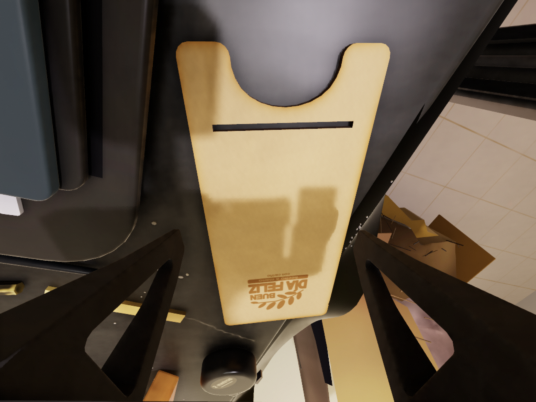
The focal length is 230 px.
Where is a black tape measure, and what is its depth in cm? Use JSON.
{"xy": [239, 366], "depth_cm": 19.3}
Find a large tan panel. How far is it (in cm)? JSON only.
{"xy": [300, 227], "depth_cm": 13.6}
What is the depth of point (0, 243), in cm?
10.1
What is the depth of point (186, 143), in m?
0.105
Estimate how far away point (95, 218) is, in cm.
10.0
